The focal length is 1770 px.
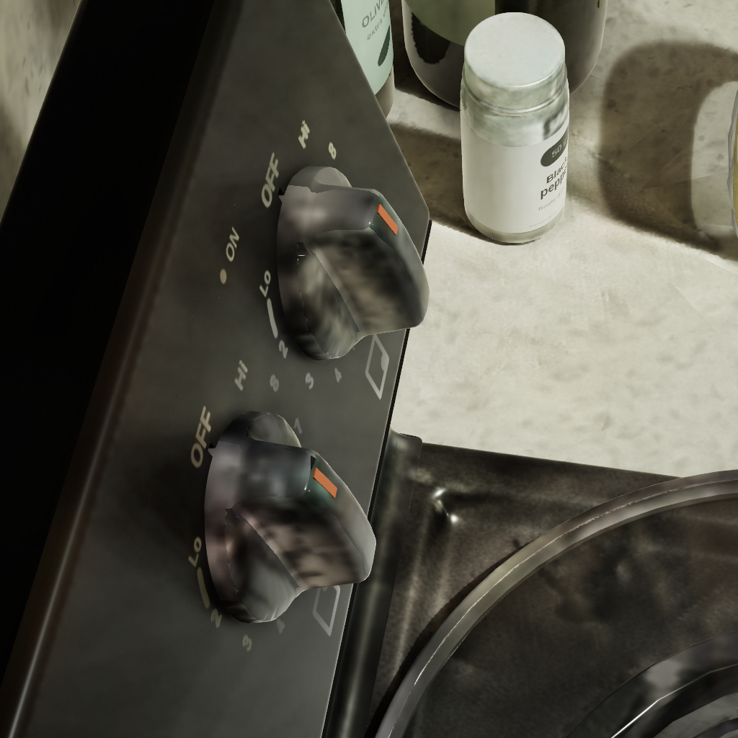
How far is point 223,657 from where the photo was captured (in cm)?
40.6

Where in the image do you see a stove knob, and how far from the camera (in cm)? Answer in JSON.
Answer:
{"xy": [341, 231], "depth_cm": 43.5}

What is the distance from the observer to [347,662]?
62.6 cm

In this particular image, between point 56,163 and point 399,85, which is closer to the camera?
point 56,163

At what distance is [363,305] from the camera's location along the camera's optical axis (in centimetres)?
45.9

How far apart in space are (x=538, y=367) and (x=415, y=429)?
0.195 ft

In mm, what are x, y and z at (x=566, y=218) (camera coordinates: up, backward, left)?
(67, -790, -88)

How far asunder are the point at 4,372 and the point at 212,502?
58 millimetres

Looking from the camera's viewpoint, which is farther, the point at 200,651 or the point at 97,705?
the point at 200,651

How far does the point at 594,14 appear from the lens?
787mm

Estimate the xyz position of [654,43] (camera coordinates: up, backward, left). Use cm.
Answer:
(15.4, -84.1, -13.5)

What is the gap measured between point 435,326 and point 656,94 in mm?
162

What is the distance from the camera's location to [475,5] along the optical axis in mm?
759

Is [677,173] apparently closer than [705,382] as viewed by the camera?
No

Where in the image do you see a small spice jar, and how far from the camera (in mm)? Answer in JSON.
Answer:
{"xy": [509, 60], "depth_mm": 705}

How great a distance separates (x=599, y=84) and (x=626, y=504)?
262mm

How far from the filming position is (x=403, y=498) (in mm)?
663

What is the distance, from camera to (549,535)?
2.090ft

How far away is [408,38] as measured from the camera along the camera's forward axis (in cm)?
82.1
